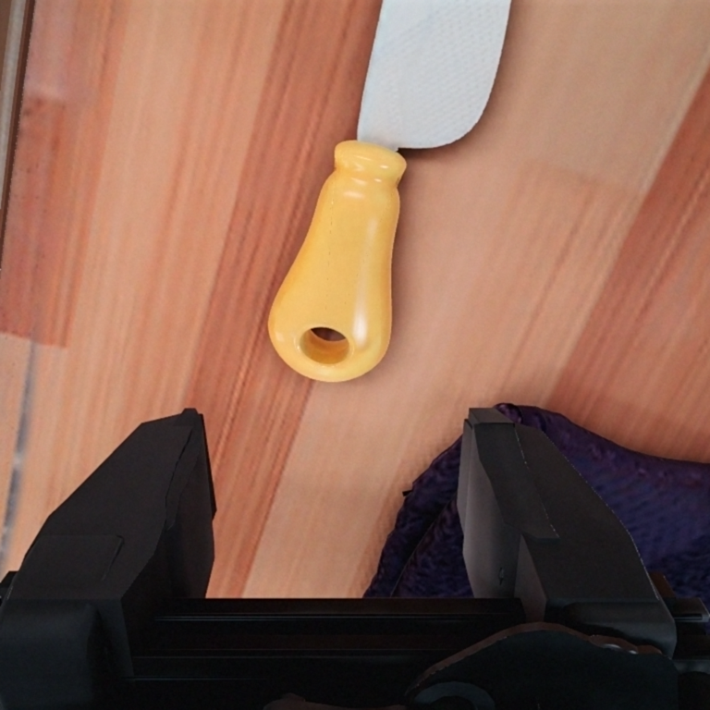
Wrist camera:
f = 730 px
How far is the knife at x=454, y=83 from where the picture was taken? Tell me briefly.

Around 146 mm.

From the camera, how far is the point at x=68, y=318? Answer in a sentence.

I'd estimate 173 mm.

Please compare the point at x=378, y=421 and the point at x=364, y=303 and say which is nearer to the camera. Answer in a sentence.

The point at x=364, y=303 is in front.

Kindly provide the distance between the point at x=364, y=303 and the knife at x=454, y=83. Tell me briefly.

Around 48 mm, point to point.

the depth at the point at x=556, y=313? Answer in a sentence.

I'd say 177 mm.

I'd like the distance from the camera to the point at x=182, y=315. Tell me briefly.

About 174 mm.

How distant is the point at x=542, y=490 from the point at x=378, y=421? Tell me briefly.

approx 85 mm

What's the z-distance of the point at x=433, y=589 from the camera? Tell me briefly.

192 mm from the camera.

